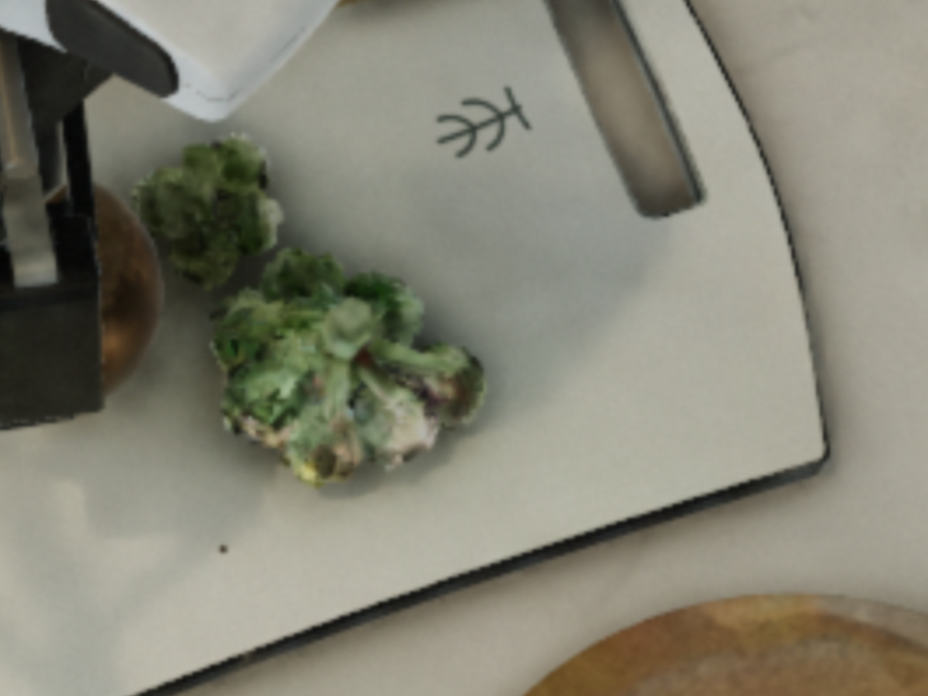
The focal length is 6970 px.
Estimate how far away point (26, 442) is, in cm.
163.1
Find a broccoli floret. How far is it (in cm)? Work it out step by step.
Position in the image: (316, 351)
Endpoints: (255, 287), (412, 460)
Size in the image = sqrt((412 - 255)**2 + (460 - 287)**2) = 234 px
Actual size ~ 5.6 cm
Distance from the camera = focal length * actual size / size in the image = 6970 * 5.6 / 234 = 166.8 cm
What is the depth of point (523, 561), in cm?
162.8
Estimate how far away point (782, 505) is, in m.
1.65
